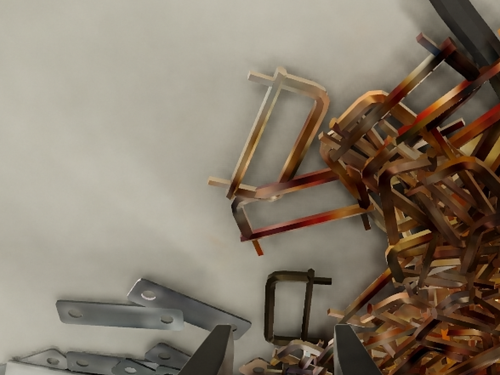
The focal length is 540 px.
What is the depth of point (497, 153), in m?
0.120
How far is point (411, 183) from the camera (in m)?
0.122
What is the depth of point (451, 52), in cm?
9.9
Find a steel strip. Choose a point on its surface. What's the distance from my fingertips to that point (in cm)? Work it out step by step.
Where the fingertips would meet: at (283, 337), depth ~ 14.8 cm
Steel strip: at (214, 315), depth ~ 16.2 cm
Ahead = object depth - fingertip depth = 16.2 - 14.8 = 1.4 cm
Right of the fingertips ~ -2.1 cm
Down from the fingertips ~ -0.4 cm
Distance = sqrt(ahead**2 + right**2 + down**2) = sqrt(1.4**2 + (-2.1)**2 + (-0.4)**2) = 2.6 cm
